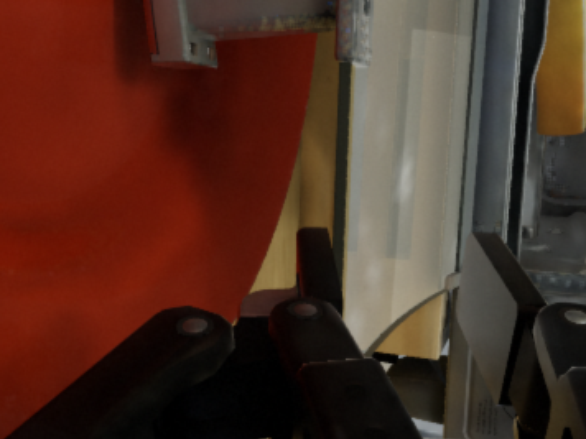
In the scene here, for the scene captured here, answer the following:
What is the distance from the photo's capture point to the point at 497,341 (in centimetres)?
14.4

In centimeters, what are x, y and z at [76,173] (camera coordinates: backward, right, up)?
(-16.9, -5.0, 1.1)

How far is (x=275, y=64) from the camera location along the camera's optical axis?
242mm

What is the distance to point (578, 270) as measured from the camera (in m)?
0.330

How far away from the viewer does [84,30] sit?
168 mm

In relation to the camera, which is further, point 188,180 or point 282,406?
point 188,180

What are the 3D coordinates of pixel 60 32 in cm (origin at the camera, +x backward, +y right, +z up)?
(-15.9, -5.0, 4.0)

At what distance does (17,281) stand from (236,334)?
41mm

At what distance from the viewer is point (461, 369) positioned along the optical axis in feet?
1.089

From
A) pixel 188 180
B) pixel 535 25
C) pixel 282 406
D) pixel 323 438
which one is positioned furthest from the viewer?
pixel 535 25

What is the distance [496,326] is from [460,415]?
204mm

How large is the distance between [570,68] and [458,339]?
0.472 feet

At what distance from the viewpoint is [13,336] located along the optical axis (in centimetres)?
12.5

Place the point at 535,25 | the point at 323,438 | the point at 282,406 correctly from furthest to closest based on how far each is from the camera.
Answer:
the point at 535,25, the point at 282,406, the point at 323,438

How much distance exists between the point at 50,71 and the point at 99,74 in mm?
19

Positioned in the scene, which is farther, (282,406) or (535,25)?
(535,25)

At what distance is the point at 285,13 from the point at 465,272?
69 mm

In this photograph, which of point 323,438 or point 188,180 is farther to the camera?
point 188,180

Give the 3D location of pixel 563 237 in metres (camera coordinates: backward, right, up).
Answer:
(-0.425, 0.149, -0.011)

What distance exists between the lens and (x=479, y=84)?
0.317 m

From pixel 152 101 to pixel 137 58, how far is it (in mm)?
13

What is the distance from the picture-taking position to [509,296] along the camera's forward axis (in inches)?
5.46

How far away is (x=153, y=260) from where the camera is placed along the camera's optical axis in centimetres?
17.8
